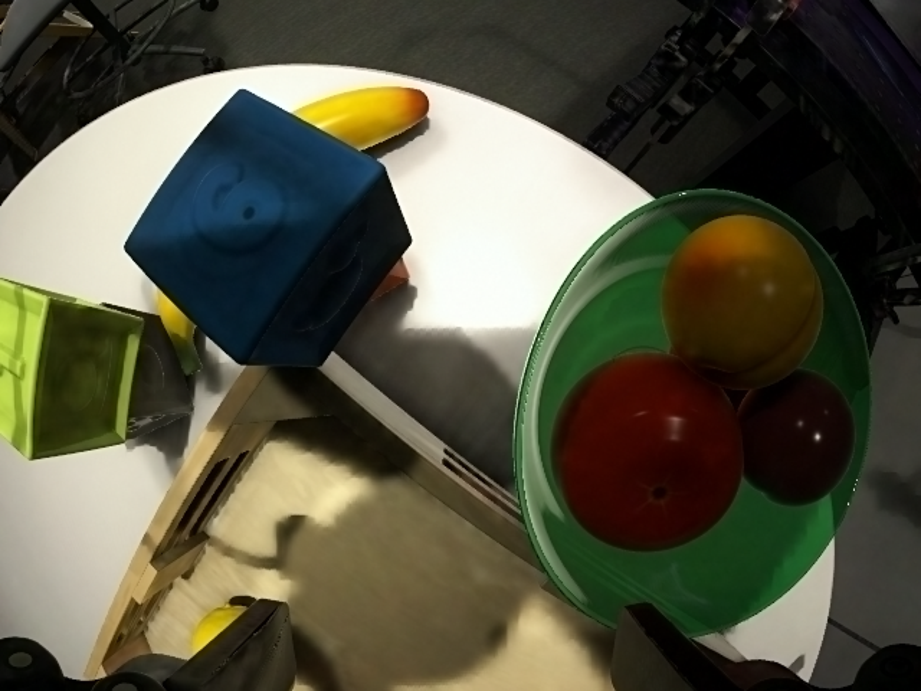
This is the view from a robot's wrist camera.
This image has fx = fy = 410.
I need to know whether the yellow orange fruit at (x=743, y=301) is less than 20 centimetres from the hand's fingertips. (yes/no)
yes
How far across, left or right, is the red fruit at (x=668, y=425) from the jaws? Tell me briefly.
From here, 6.4 centimetres to the right.
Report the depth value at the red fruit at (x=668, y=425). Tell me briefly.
11.2 centimetres or so.
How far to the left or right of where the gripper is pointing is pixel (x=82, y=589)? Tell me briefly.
27.9 centimetres to the left or so.
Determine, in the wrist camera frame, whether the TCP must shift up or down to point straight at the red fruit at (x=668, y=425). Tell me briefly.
Go up to aim at the red fruit at (x=668, y=425).
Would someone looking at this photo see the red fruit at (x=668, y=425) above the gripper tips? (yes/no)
Yes.
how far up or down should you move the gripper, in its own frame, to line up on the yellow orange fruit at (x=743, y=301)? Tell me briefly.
You'd move 7.8 centimetres up.
